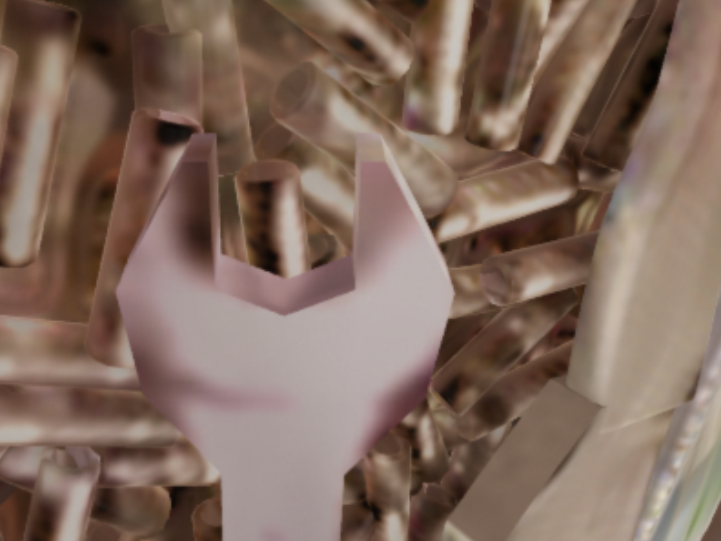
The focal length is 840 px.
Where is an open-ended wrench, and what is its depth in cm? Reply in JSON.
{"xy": [228, 350], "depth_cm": 6.7}
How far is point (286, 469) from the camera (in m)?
0.07
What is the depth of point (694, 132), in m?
0.12
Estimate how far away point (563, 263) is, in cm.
14.0
